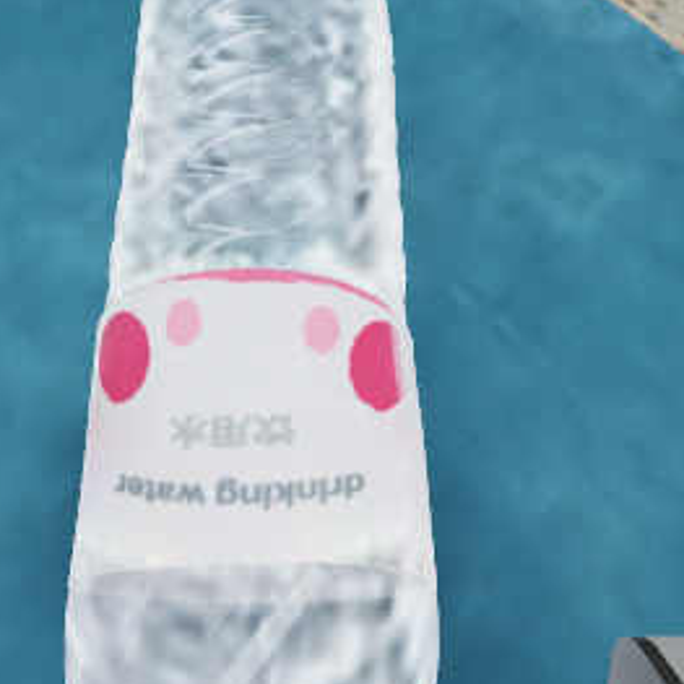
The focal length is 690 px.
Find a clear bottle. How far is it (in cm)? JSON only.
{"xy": [266, 563], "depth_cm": 9.2}
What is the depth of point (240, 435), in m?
0.10
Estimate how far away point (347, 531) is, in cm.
9.7
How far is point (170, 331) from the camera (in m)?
0.11
